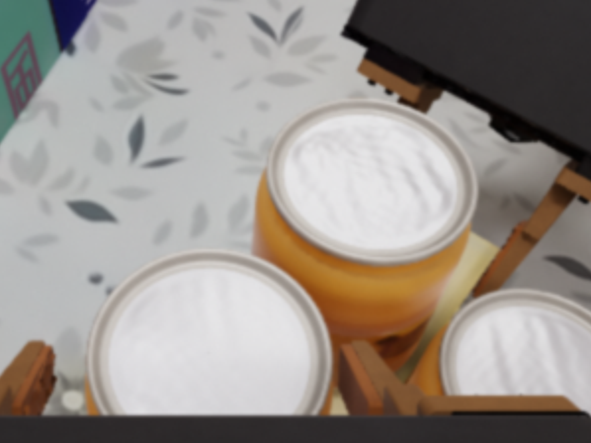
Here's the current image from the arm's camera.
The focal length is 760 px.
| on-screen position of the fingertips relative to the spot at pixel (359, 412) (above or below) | above |
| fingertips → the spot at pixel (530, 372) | 10.7 centimetres |
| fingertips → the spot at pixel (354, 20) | 16.5 centimetres |
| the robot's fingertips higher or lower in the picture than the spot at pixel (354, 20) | lower |
